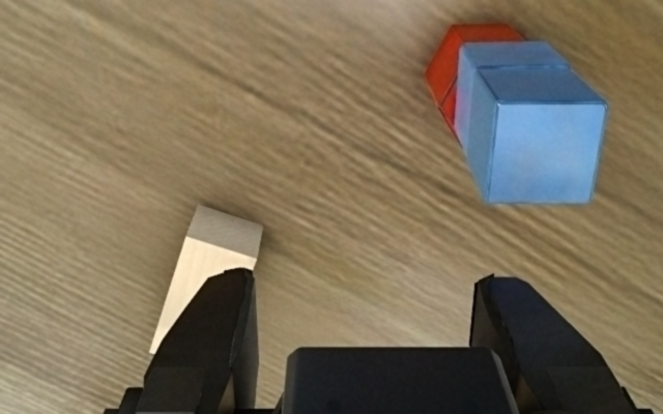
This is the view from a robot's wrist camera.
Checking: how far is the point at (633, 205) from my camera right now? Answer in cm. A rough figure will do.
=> That's 30 cm.
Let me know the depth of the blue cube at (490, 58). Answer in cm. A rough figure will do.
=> I'd say 21 cm.
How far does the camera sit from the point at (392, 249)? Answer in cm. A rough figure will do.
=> It's roughly 31 cm from the lens.
